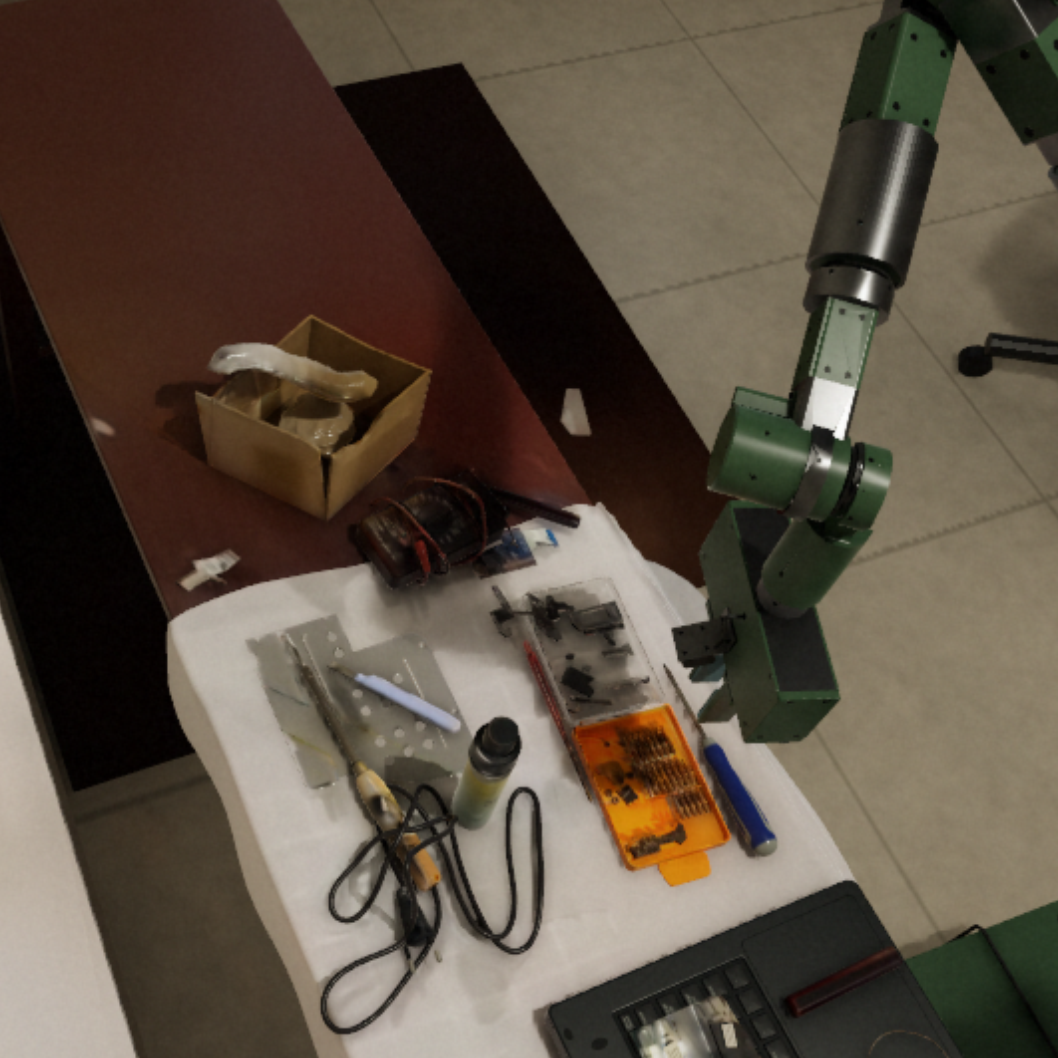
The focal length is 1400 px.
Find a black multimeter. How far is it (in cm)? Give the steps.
Location: (393, 562)
Endpoints: (372, 514), (406, 583)
Size in pixels = sqrt((406 - 372)^2 + (583 - 514)^2) = 77 px
Actual size ≈ 6.9 cm
Depth = focal length * actual size / size in pixels = 1400 * 6.9 / 77 = 125.5 cm
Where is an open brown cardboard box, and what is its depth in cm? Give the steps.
Location: (329, 433)
Endpoints: (269, 493), (343, 332)
Size in pixels = sqrt((343 - 269)^2 + (493 - 332)^2) = 177 px
Actual size ≈ 15.7 cm
Depth = focal length * actual size / size in pixels = 1400 * 15.7 / 177 = 124.2 cm
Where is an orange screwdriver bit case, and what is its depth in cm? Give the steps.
Location: (646, 724)
Endpoints: (564, 586), (691, 882)
Size in pixels = sqrt((691 - 564)^2 + (882 - 586)^2) = 322 px
Actual size ≈ 27.2 cm
Depth = focal length * actual size / size in pixels = 1400 * 27.2 / 322 = 118.3 cm
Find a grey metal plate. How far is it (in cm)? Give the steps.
Location: (277, 668)
Endpoints: (283, 736), (440, 669)
Size in pixels = sqrt((440 - 283)^2 + (736 - 669)^2) = 171 px
Actual size ≈ 14.5 cm
Depth = focal length * actual size / size in pixels = 1400 * 14.5 / 171 = 118.7 cm
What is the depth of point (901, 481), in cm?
228.9
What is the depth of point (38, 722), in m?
1.816
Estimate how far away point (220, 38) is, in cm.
157.8
